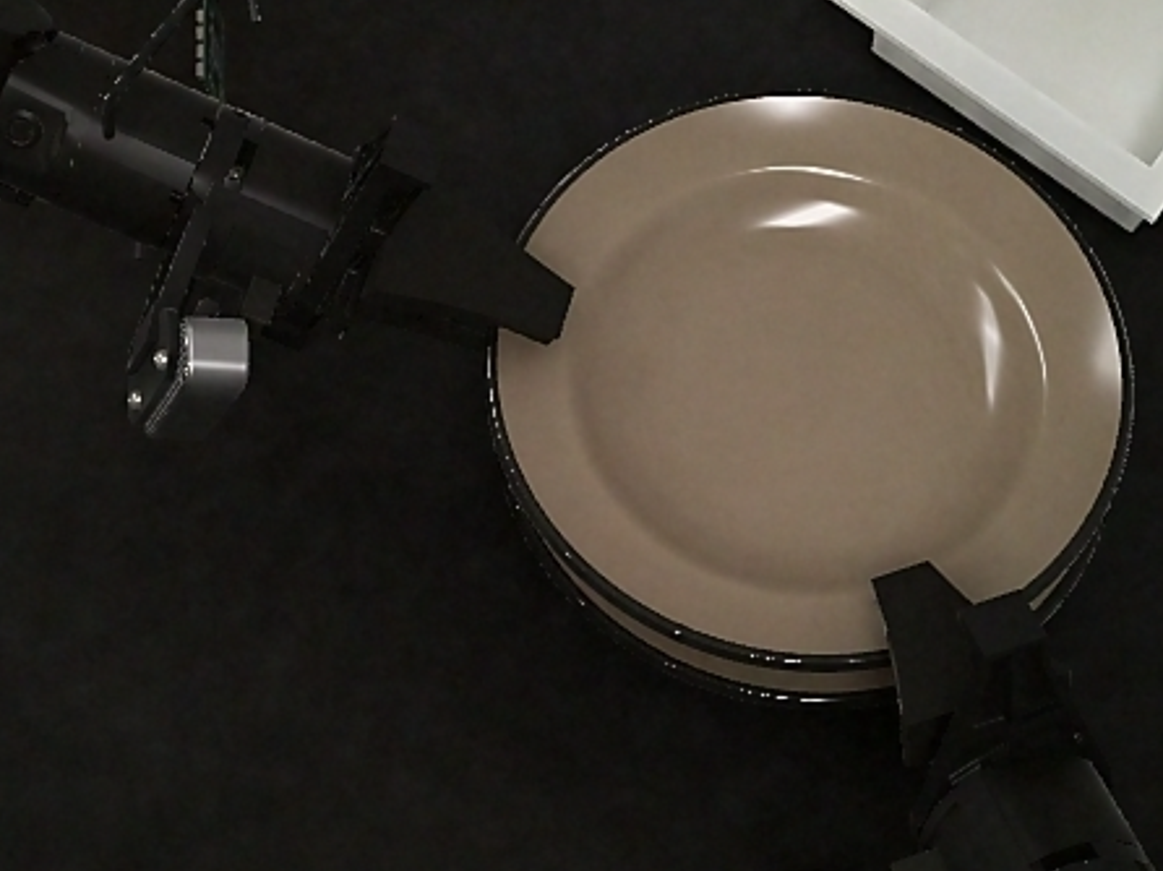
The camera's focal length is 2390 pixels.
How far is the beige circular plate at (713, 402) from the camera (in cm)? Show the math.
Actual size ≈ 22.9 cm
Edge pixels: (522, 506), (1089, 248)
Size in the image = √((1089 - 522)² + (506 - 248)²) = 623 px
Distance = focal length × actual size / size in the image = 2390 × 22.9 / 623 = 87.9 cm
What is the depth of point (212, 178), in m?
0.814
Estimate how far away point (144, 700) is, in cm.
88.4
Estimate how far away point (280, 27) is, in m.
1.021
